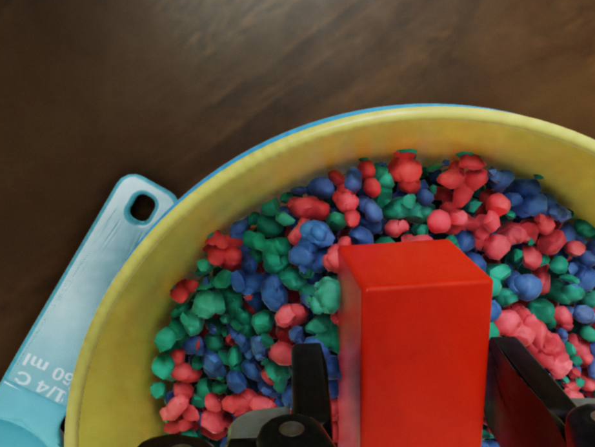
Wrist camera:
Which one is more in the foreground, the spot at pixel (383, 145) or the spot at pixel (48, 274)?
The spot at pixel (383, 145).
Which one is more in the foreground, the spot at pixel (456, 323) or the spot at pixel (279, 124)?
The spot at pixel (456, 323).
Which one is more in the foreground, the spot at pixel (131, 244) or the spot at pixel (370, 272)?
The spot at pixel (370, 272).
Find the distance between the spot at pixel (214, 79) and the camera. Use m.
0.219 metres.
How far is the spot at pixel (383, 145) from the spot at pixel (279, 124)? Use m.
0.063 metres.
In the actual world, the spot at pixel (456, 323) is how far from the spot at pixel (214, 79)? Use m.
0.114 metres.
